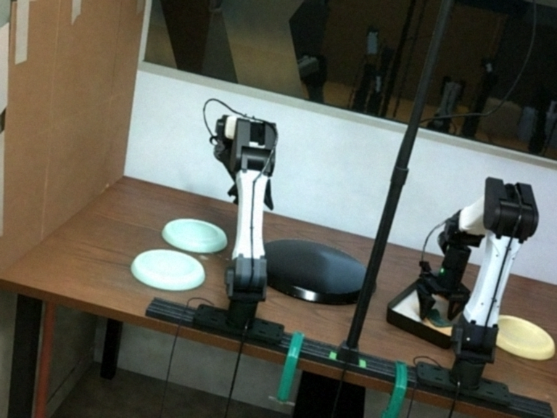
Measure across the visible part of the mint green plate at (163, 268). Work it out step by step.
Real size: about 18.0 cm
Edge pixels: (131, 264), (204, 275)
Size in the image = sqrt((204 - 131)^2 + (275 - 264)^2) = 74 px
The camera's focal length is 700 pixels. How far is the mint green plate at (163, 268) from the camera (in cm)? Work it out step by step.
Distance from the camera = focal length * real size / size in the image = 700 * 18.0 / 74 = 170.3 cm
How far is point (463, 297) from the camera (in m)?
1.72
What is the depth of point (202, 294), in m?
1.69
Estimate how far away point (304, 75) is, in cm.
215.6
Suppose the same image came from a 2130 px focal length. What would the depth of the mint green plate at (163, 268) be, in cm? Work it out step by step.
Distance from the camera = focal length * real size / size in the image = 2130 * 18.0 / 74 = 518.1 cm
